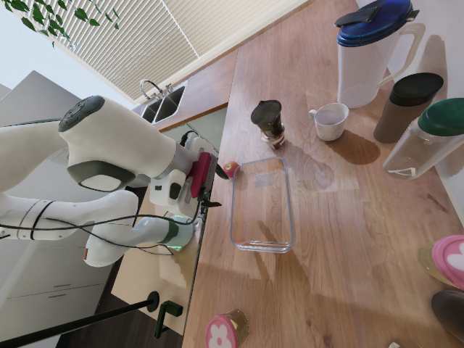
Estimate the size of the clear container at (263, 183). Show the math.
Actual size ~ 27.8 cm
Edge pixels: (262, 158), (262, 251)
Size in pixels = 251 - 158 = 93 px
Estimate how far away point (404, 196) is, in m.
0.340
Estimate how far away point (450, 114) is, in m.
0.213
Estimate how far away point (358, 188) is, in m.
0.389
